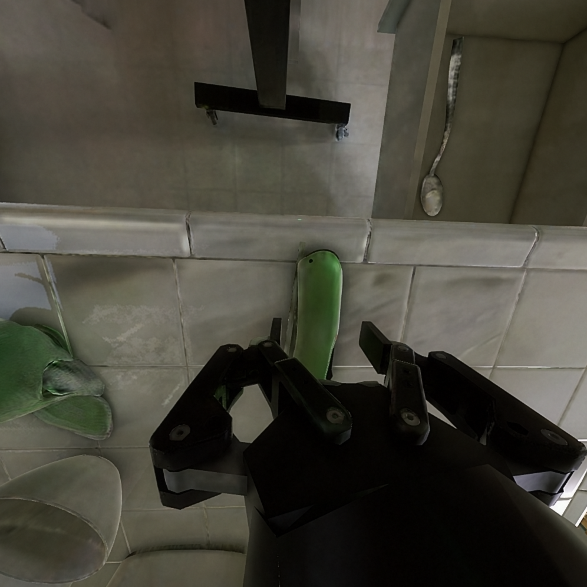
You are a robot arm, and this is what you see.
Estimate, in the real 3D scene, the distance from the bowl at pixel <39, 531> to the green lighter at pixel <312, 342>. Approx. 14.4 inches.
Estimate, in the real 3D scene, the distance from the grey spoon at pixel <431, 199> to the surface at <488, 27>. Approx. 8.5 inches.
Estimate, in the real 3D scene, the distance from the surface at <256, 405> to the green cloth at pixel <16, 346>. Approx. 8.5 inches.
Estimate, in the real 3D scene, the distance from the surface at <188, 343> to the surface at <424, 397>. Approx. 7.9 inches.
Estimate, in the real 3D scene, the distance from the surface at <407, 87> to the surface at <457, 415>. Approx. 14.4 inches.
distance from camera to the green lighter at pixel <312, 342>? Approx. 7.5 inches.
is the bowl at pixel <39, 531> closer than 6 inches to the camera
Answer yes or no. No.
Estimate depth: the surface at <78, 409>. Approx. 8.5 inches.
